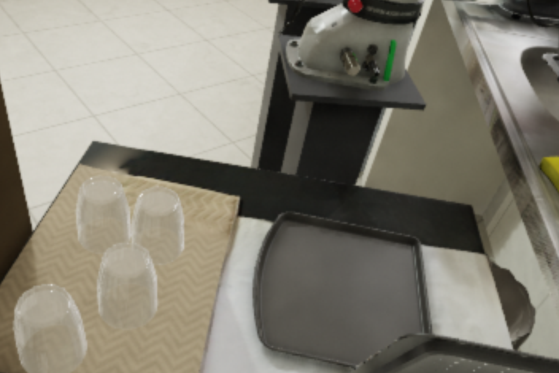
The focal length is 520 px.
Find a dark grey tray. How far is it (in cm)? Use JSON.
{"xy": [364, 297], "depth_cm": 73.2}
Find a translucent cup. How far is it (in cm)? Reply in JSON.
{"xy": [53, 318], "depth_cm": 54.5}
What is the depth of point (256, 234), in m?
0.804
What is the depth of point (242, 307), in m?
0.698
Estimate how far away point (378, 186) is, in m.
2.109
